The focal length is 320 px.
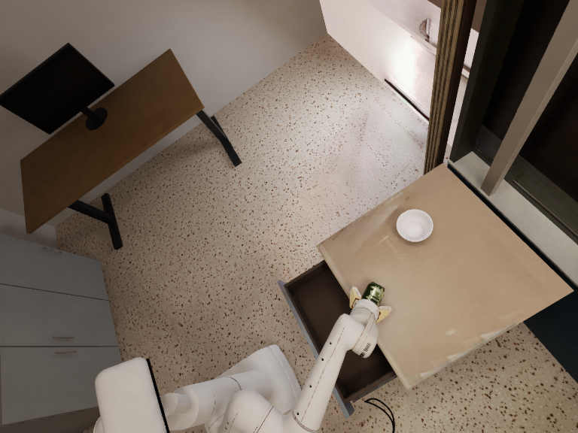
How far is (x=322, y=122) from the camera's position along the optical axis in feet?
8.525

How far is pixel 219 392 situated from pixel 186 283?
1336 mm

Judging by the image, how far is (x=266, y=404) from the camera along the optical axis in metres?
0.929

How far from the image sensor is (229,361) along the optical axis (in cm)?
212.6

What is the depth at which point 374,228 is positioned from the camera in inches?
49.46

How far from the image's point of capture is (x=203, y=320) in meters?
2.295

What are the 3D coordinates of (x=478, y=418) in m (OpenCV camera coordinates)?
(0.962, 1.027, 1.605)

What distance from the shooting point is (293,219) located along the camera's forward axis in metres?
2.358

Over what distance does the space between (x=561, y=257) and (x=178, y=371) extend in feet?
7.407

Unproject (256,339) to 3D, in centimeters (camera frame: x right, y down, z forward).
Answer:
(-22.0, 82.6, 212.0)

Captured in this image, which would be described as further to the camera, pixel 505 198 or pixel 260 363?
pixel 260 363

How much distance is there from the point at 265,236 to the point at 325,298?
3.408 feet

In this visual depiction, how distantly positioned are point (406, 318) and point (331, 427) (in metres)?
1.106

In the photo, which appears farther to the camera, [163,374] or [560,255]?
[163,374]

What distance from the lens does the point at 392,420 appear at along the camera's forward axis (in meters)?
1.716

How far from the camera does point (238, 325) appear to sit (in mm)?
2196

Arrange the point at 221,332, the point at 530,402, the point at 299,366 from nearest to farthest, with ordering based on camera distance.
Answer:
1. the point at 530,402
2. the point at 299,366
3. the point at 221,332
